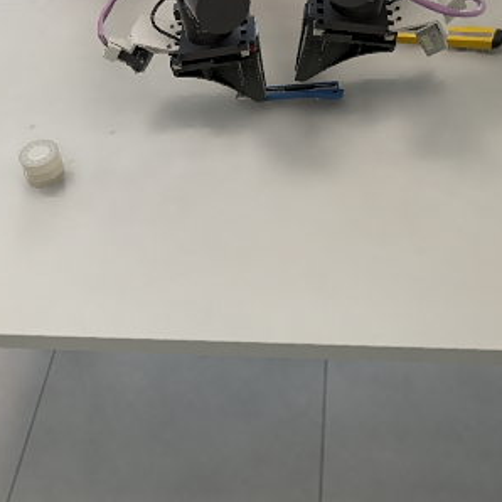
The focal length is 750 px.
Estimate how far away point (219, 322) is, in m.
0.734
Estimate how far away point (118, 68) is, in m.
1.039
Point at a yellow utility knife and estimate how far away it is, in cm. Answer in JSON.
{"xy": [465, 36], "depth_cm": 93.9}
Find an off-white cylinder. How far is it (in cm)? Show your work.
Position in the image: (24, 160)
Edge pixels: (22, 166), (58, 147)
Size in the image = sqrt((58 - 22)**2 + (166 - 147)**2) = 41 px
Real size ~ 4.7 cm
Distance = focal length * real size / size in the image = 750 * 4.7 / 41 = 86.0 cm
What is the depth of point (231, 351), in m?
0.730
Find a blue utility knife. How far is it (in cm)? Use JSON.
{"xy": [272, 91], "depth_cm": 92.8}
